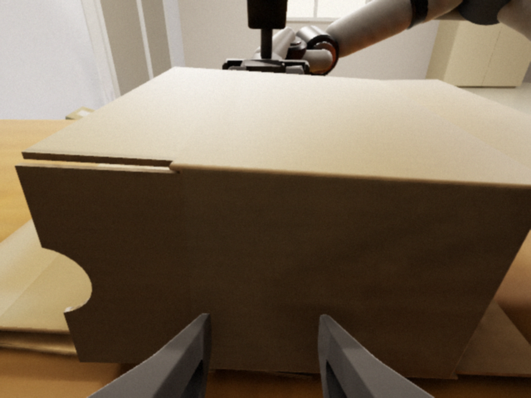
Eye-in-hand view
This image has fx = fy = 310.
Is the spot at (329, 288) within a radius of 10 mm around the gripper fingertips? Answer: no
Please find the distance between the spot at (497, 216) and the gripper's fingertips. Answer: about 90 mm
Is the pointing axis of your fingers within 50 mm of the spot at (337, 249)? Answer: yes
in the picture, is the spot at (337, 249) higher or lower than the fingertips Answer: higher
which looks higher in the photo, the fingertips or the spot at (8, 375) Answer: the fingertips
